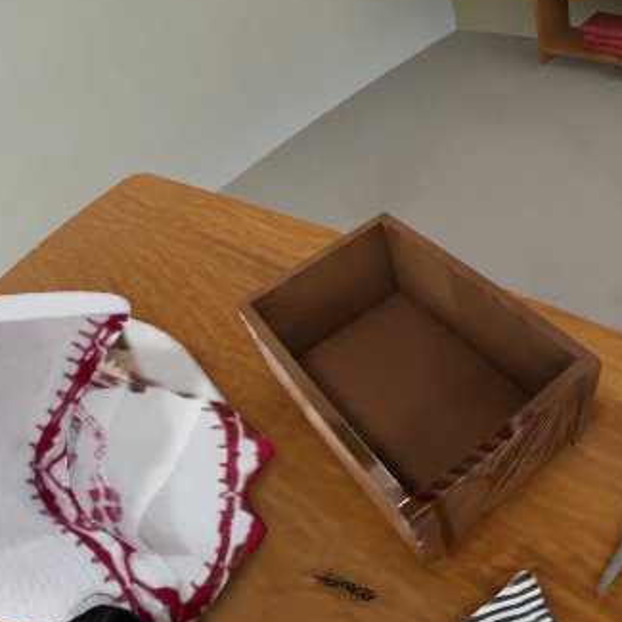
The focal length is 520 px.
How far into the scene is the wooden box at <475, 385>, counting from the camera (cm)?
34.1
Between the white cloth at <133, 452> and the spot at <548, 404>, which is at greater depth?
white cloth at <133, 452>
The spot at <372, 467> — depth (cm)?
24.4
